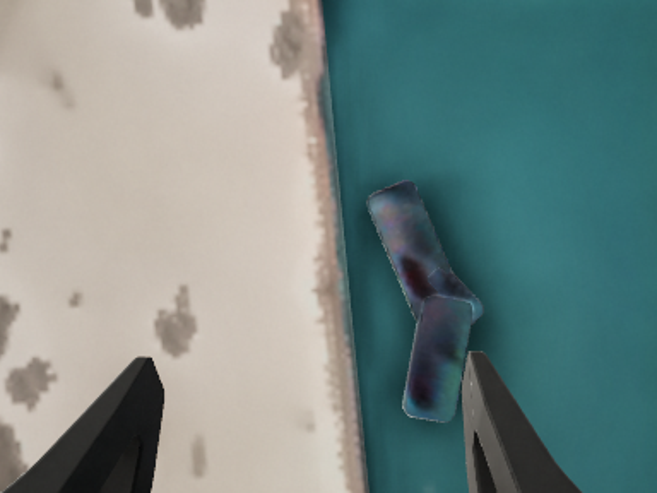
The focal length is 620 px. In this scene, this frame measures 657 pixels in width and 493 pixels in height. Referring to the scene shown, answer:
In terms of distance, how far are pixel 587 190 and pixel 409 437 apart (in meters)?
0.091

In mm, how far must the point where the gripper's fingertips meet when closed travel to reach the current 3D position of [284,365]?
52

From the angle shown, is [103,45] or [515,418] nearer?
[515,418]

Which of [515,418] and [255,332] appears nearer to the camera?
[515,418]

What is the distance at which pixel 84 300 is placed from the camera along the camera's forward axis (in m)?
0.180

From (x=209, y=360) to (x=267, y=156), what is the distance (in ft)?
0.200

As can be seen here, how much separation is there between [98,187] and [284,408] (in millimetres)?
82

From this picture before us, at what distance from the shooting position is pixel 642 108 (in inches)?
7.14

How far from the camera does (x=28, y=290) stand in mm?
180

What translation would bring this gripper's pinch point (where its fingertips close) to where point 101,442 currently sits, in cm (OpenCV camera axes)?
(-3.4, 0.7, -2.4)

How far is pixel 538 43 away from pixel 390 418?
0.120m

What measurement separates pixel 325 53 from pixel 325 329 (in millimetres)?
80

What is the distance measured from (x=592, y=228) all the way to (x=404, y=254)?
5.8 cm

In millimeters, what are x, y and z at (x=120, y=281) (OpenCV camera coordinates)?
(-59, 10, 180)

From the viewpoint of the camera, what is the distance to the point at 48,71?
0.587ft

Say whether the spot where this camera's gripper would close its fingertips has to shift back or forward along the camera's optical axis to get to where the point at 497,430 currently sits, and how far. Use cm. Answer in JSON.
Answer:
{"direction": "back", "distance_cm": 3.2}

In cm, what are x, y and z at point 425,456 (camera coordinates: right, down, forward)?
(2.9, 6.3, 18.4)

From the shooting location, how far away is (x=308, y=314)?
0.591ft

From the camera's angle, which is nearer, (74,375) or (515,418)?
(515,418)

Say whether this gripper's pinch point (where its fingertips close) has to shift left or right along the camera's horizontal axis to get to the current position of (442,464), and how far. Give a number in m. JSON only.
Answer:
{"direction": "right", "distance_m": 0.038}

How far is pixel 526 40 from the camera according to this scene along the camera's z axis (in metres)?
0.182

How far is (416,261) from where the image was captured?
177mm

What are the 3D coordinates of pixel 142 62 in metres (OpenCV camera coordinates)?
(-0.052, -0.052, 0.179)

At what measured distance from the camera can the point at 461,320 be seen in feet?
0.576

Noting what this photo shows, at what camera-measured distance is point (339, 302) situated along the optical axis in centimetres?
18.0
